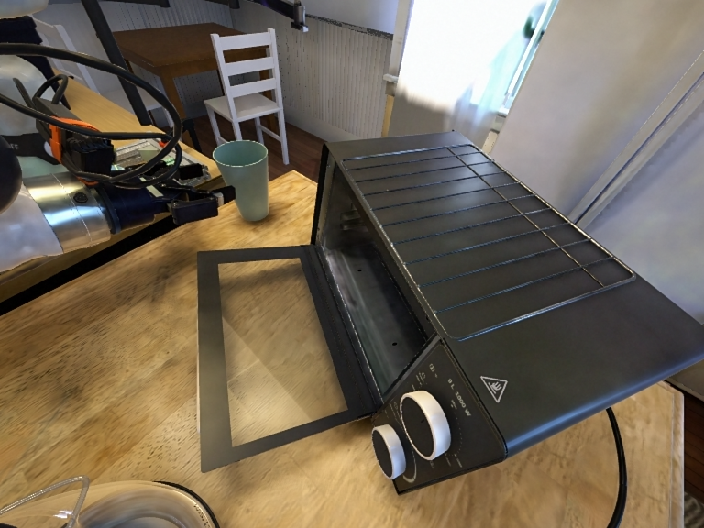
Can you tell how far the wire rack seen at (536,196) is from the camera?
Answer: About 0.309 m.
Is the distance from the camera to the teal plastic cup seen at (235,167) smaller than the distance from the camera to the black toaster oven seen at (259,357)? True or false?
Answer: False.
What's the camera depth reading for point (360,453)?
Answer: About 0.319 m.
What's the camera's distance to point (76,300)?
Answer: About 0.418 m.
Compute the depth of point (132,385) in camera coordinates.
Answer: About 0.348 m.
